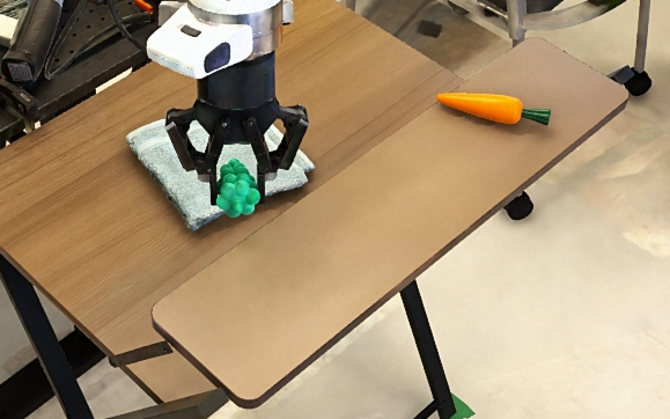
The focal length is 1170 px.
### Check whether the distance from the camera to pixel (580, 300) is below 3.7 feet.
No.

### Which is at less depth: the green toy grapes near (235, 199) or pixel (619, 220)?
The green toy grapes near (235, 199), I think.

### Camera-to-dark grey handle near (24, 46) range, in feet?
4.9 feet, roughly.

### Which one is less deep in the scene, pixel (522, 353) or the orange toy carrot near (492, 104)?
The orange toy carrot near (492, 104) is closer.

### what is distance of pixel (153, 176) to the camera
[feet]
Depth: 4.7 feet.

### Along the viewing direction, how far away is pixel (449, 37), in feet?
It's roughly 9.1 feet from the lens.

